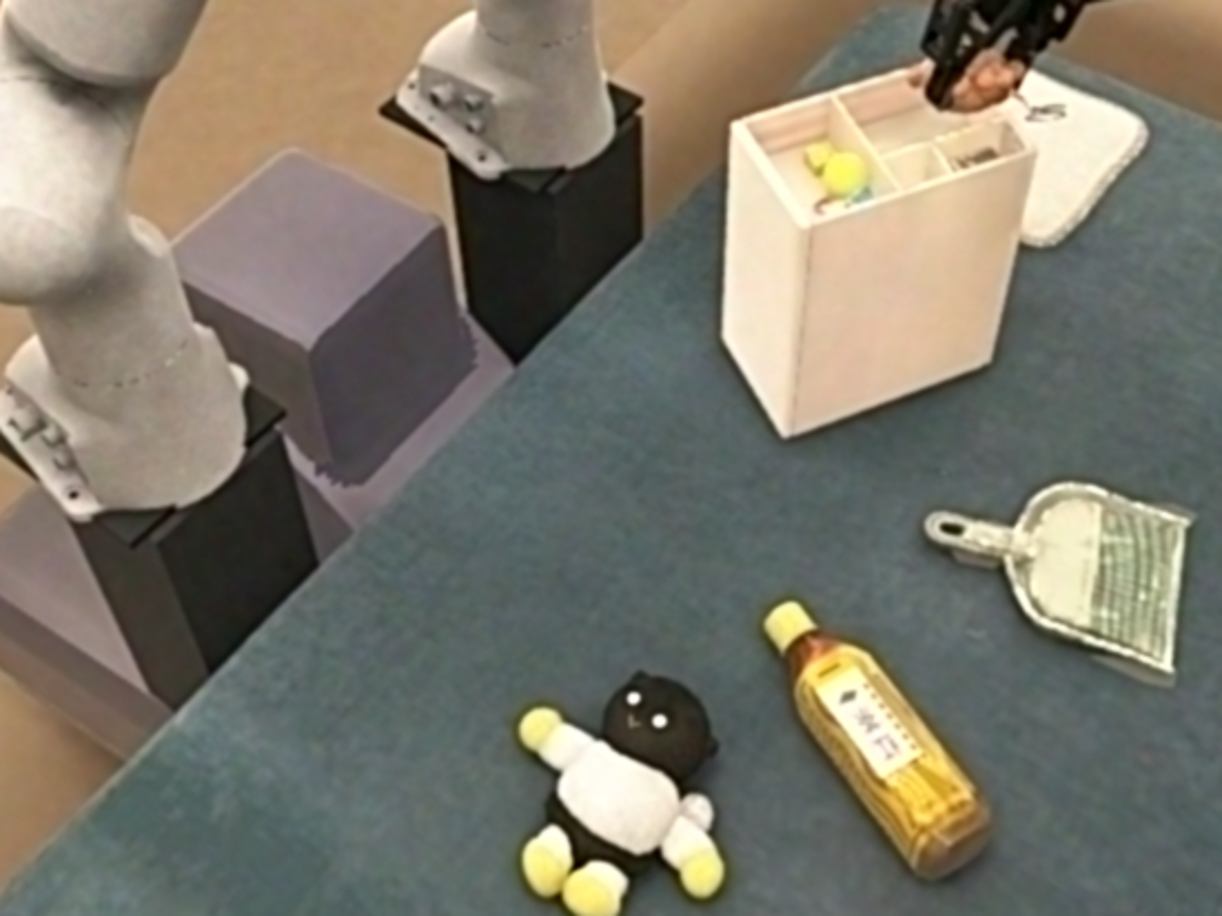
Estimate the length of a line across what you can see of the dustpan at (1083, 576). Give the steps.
Physical span ~ 18.9 cm
Endpoints: (936, 544), (1177, 597)
Span in the image = sqrt((1177 - 936)**2 + (597 - 544)**2) = 247 px
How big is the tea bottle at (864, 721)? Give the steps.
Physical span ~ 19.3 cm
Endpoints: (800, 636), (967, 860)
Span in the image = sqrt((967 - 800)**2 + (860 - 636)**2) = 279 px
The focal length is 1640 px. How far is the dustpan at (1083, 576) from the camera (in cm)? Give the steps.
Depth = focal length * physical span / span in the image = 1640 * 18.9 / 247 = 125.5 cm
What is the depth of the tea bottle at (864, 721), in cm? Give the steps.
Depth = focal length * physical span / span in the image = 1640 * 19.3 / 279 = 113.4 cm
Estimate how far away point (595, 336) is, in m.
1.442
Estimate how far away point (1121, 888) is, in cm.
111.3
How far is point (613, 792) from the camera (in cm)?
110.2
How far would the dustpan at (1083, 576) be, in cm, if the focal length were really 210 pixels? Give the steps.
Depth = focal length * physical span / span in the image = 210 * 18.9 / 247 = 16.1 cm
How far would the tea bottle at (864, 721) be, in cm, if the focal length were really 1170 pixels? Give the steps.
Depth = focal length * physical span / span in the image = 1170 * 19.3 / 279 = 80.9 cm
